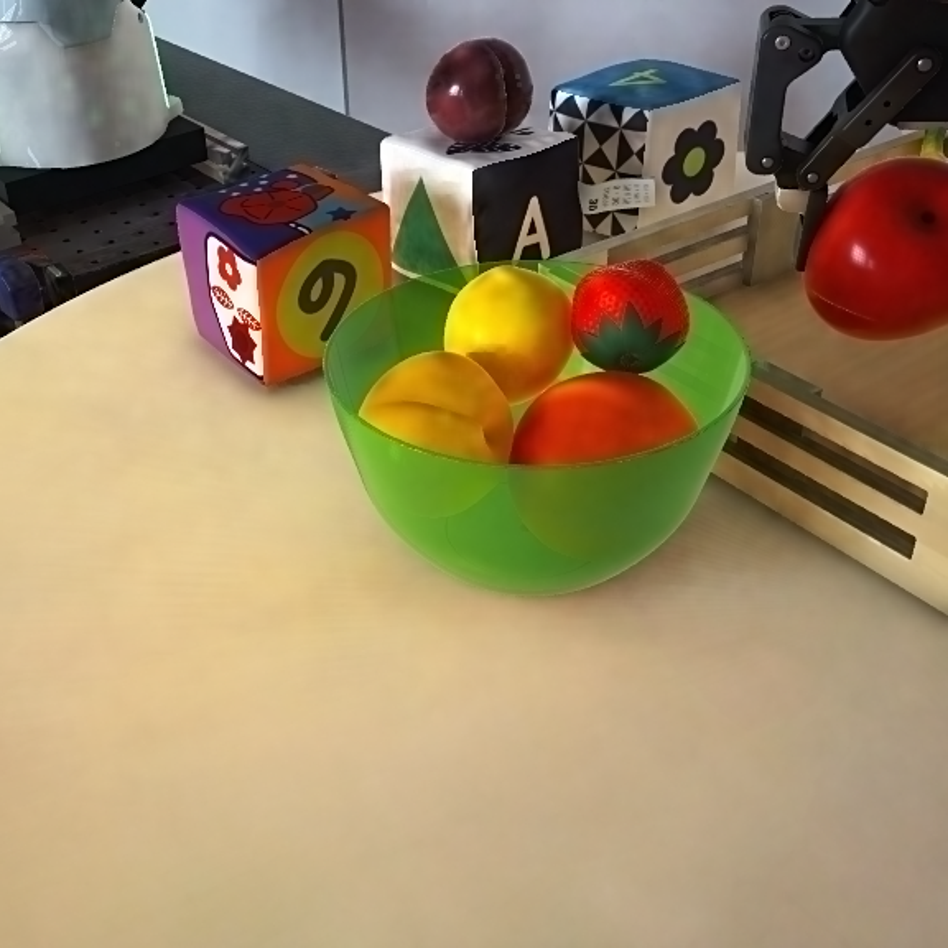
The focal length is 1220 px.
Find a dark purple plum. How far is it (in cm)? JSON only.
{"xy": [499, 97], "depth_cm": 61.9}
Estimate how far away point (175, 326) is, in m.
0.671
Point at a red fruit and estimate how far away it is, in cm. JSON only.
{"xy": [650, 310], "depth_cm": 45.1}
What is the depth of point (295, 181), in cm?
62.1
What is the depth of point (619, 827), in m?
0.376
